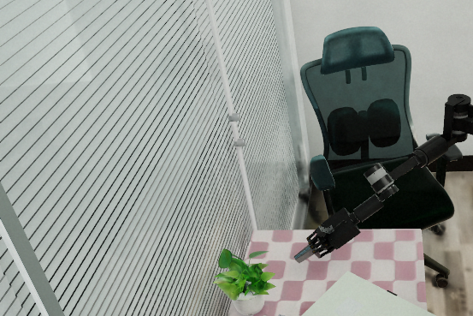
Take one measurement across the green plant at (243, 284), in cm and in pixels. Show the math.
Real size ≈ 16.4 cm
Endpoints: (216, 275), (269, 294)
Size in the image = √((269 − 216)² + (294 − 275)²) = 56 px
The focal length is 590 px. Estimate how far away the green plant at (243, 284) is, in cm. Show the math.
Depth = focal length × real size ÷ size in the image = 590 × 16.4 ÷ 56 = 172.8 cm
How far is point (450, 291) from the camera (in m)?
2.780
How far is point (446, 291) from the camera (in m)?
2.783
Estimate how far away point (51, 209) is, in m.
1.029
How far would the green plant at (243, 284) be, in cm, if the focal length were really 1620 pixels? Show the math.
Depth = focal length × real size ÷ size in the image = 1620 × 16.4 ÷ 56 = 474.4 cm
